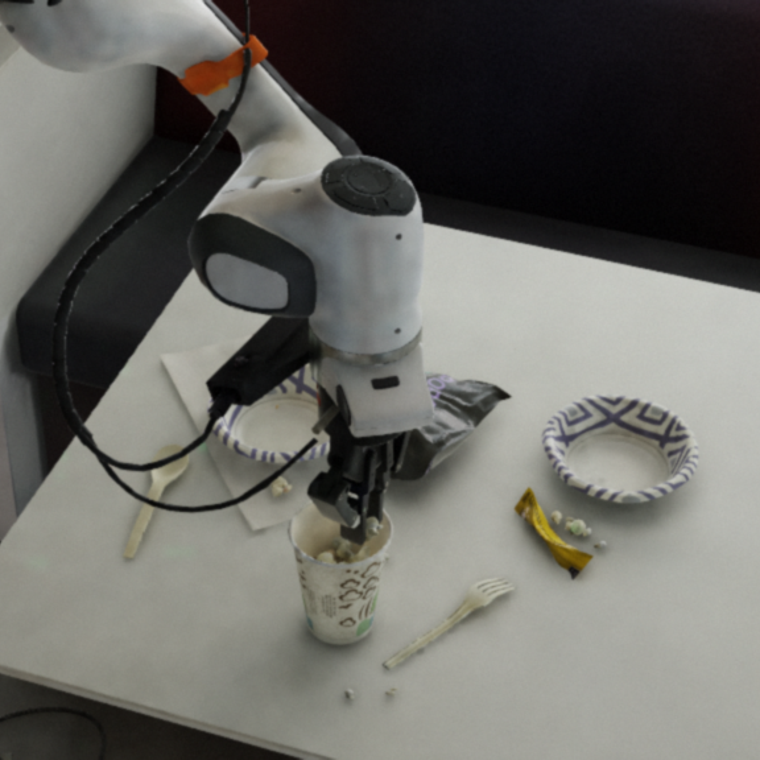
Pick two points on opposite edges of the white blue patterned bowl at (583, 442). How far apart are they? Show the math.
Actual size ≈ 14.8 cm
Edges: (545, 449), (697, 449)
Size in the image = 697 - 545 = 152 px
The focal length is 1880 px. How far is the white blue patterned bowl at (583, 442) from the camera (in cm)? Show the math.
Depth = focal length · actual size / size in the image = 1880 · 14.8 / 152 = 183.1 cm
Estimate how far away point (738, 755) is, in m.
1.577
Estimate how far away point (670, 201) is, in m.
2.565
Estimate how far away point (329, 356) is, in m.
1.437
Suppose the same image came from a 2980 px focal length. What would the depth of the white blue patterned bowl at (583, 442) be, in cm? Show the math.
Depth = focal length · actual size / size in the image = 2980 · 14.8 / 152 = 290.2 cm
